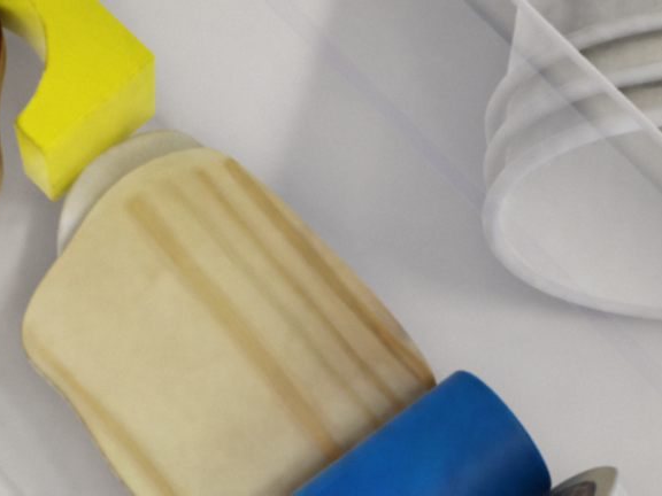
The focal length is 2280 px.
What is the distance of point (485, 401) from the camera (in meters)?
0.430

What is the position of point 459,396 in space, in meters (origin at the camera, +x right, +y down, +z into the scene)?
(0.024, 0.028, 0.433)

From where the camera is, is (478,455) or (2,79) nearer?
(478,455)

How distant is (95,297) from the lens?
45.0 centimetres

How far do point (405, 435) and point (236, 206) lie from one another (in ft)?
0.200

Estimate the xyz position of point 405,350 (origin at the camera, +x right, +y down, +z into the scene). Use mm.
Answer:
(15, 20, 449)

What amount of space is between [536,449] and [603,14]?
83 mm

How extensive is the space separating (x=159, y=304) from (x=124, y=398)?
0.066 ft

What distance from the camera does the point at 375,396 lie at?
0.446m

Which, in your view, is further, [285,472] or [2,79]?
[2,79]

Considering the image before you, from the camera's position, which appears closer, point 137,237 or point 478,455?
point 478,455

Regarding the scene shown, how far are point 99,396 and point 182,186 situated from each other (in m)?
0.046

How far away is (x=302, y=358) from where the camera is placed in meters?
0.448

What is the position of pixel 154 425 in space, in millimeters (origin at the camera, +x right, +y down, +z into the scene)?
(-34, 34, 443)

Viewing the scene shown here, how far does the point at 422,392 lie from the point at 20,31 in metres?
0.113

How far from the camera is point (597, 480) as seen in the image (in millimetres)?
420

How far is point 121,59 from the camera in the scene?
44.3cm

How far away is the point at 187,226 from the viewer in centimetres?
45.5

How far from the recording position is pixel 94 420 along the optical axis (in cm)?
44.3

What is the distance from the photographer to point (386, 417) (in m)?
0.445
